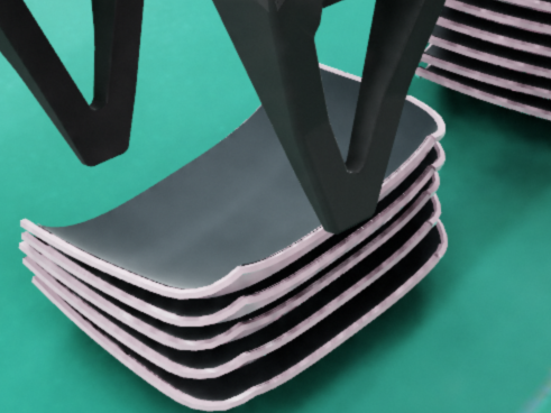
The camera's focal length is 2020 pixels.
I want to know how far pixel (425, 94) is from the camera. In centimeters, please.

62 cm

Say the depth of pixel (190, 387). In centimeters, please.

52 cm

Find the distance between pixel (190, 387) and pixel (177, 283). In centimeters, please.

3 cm

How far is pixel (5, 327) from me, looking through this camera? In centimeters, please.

54 cm

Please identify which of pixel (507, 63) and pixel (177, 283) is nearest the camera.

Pixel (177, 283)

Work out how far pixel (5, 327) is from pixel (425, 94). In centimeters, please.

16 cm

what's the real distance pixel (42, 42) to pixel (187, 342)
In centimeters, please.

9 cm

